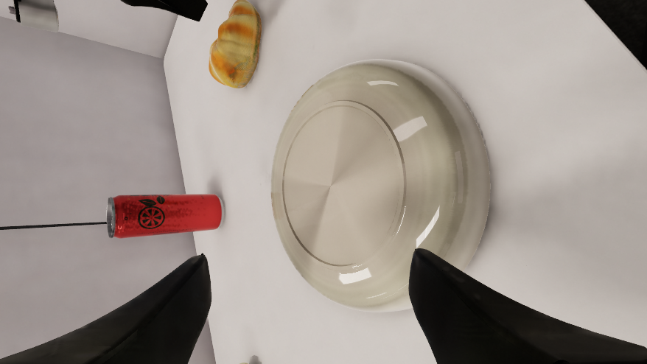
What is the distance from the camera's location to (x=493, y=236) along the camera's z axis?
0.187m

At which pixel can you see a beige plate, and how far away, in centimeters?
[332,175], 23.7 centimeters

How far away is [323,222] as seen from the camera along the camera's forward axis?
244 mm

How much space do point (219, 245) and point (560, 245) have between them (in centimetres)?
42.5

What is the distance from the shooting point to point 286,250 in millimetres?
284

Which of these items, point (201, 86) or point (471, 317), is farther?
point (201, 86)

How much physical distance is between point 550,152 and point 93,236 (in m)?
0.568

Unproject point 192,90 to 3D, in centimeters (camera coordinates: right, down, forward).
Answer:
(-24.9, -17.3, 55.3)

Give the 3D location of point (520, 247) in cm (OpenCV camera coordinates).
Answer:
(11.2, 3.8, 17.7)

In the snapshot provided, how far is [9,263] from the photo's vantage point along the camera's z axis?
37.1 centimetres

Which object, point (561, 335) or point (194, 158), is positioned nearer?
point (561, 335)

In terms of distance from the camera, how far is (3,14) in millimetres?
501

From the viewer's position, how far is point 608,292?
0.496 feet

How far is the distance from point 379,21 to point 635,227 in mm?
208

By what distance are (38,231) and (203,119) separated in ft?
0.964

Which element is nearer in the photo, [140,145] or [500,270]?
[500,270]

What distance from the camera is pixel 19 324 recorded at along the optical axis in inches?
13.80

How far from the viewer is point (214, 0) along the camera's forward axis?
483 millimetres

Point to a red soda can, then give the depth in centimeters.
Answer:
(141, 222), 36.8 centimeters
